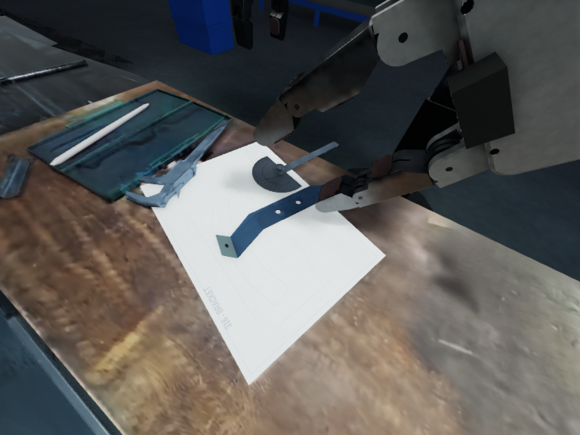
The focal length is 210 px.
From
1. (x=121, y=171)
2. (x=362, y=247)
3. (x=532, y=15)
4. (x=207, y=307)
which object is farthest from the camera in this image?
(x=121, y=171)

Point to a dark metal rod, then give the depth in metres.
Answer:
(49, 71), 0.557 metres

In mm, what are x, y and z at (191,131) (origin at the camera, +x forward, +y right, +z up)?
(392, -188, 165)

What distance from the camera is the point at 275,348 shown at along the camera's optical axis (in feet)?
0.68

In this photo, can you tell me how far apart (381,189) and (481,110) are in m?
0.10

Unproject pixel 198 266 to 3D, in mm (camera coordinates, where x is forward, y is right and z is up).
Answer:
(247, -109, -58)

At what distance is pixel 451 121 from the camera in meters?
0.60

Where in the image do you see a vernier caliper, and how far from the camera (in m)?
(183, 174), 0.320 m

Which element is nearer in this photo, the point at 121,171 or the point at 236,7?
the point at 121,171

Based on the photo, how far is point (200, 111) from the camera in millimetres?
433

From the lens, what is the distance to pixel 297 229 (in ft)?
0.95

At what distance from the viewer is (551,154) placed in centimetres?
14.1

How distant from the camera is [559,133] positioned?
0.13 meters

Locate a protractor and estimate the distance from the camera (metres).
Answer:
(264, 173), 0.343 metres

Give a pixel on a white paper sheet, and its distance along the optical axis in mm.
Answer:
[303,276], 251 mm

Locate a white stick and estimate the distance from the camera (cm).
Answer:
[113,127], 36.9 cm

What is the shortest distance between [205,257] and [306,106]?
7.96 inches

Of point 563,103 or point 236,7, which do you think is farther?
point 236,7

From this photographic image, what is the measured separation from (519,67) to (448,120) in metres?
0.62

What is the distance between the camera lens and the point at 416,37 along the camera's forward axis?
11.9 cm

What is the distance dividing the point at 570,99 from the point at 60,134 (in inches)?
23.72

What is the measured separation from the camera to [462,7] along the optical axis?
4.12 inches

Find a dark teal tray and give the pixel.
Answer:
[163, 138]
